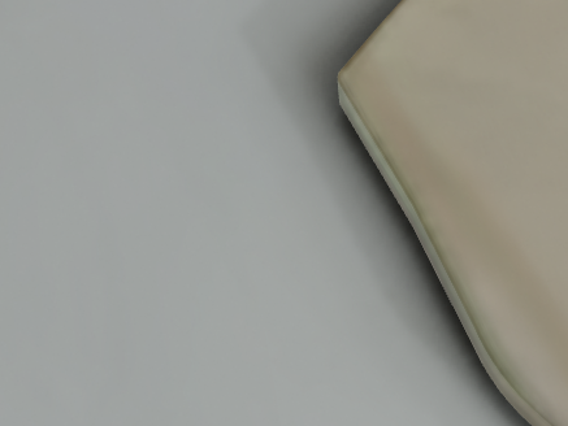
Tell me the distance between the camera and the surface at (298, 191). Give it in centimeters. 25.1
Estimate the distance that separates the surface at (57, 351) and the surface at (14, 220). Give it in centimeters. 1.7
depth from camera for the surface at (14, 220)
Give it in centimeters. 25.3
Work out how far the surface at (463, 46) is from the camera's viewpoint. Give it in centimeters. 24.7
